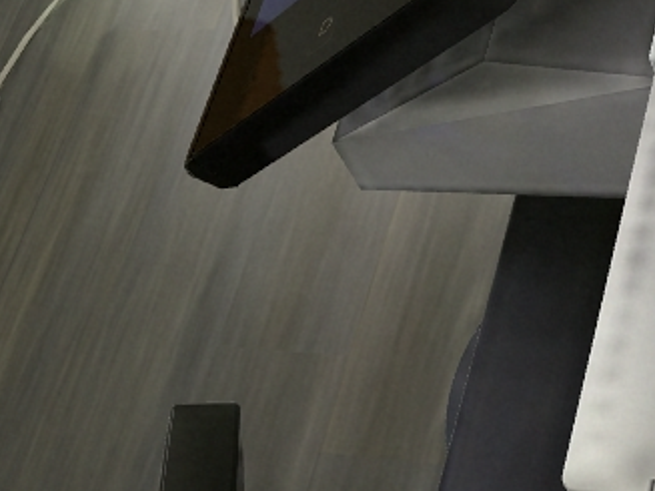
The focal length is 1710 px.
What's the camera depth reading for the spot at pixel 571,211? I need it in feet.

2.2

What's the range from the camera to the spot at pixel 479,419? I need it in feet.

2.1

From where this photo was taken, how far away is the spot at pixel 105,69? I need it in feet.

6.8

What is the direct line distance between the spot at pixel 165,63 and the spot at pixel 571,211? I need it in feet.

4.6

Camera-to-spot at pixel 173,285 range? I need it in feet.

6.1

Tell me how far into the scene the spot at pixel 359,381 sits, measured from the camera. I need it in feet.

5.5

Determine whether the spot at pixel 289,233 is located at a distance greater than 10 ft from the camera.

No

